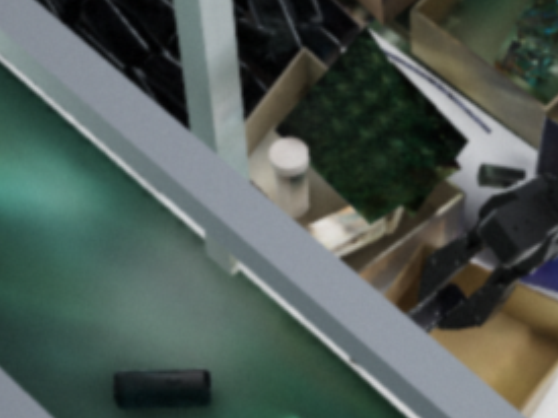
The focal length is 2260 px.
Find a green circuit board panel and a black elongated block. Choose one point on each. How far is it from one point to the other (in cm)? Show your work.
Green circuit board panel: pixel (396, 141), depth ≈ 234.4 cm
Black elongated block: pixel (189, 394), depth ≈ 225.0 cm
Gap across the image ≈ 33.1 cm
Depth gap = 234.4 − 225.0 = 9.4 cm
Straight-line distance = √(gap across the image² + depth gap²) = √(33.1² + 9.4²) = 34.4 cm
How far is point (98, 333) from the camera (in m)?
2.318
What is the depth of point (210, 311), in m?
2.335
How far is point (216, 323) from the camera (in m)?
2.328
